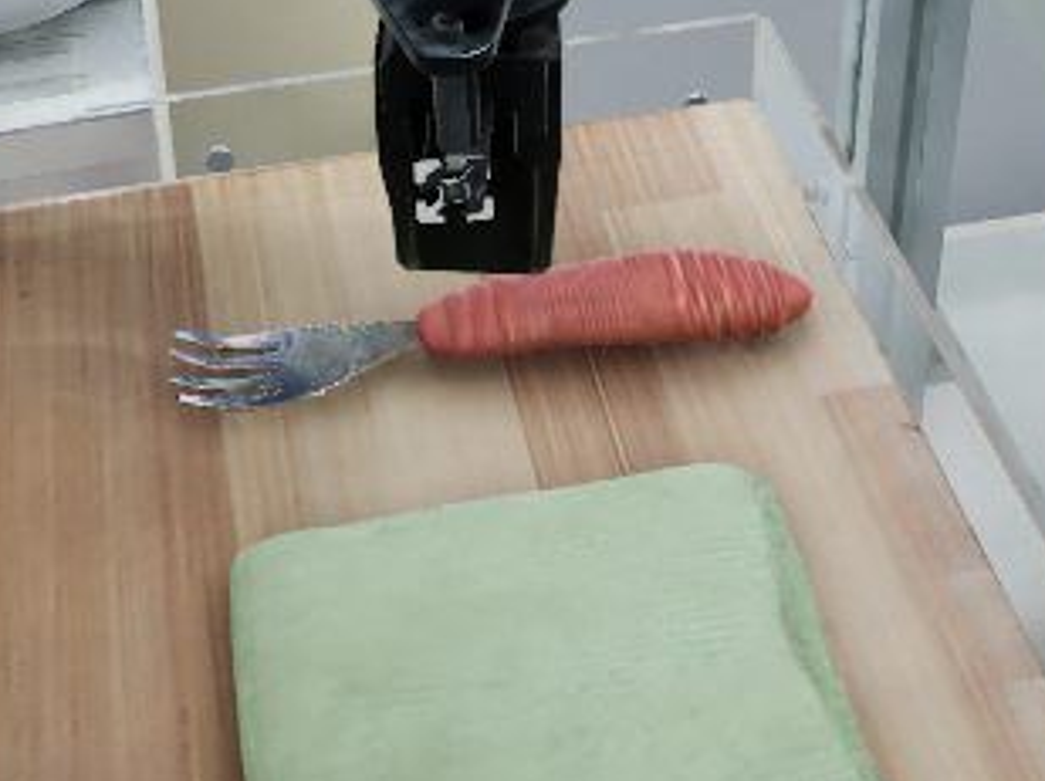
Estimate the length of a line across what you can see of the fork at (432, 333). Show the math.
Physical span ≈ 12.6 cm
Endpoints: (199, 367), (801, 280)
Span in the image = sqrt((801 - 199)^2 + (367 - 280)^2) = 608 px
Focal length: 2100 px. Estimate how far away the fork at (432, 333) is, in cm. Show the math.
Depth = focal length * physical span / span in the image = 2100 * 12.6 / 608 = 43.5 cm
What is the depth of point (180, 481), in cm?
41.3
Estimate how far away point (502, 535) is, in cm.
38.6
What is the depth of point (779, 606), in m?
0.37
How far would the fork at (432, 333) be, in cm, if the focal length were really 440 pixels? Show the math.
Depth = focal length * physical span / span in the image = 440 * 12.6 / 608 = 9.1 cm
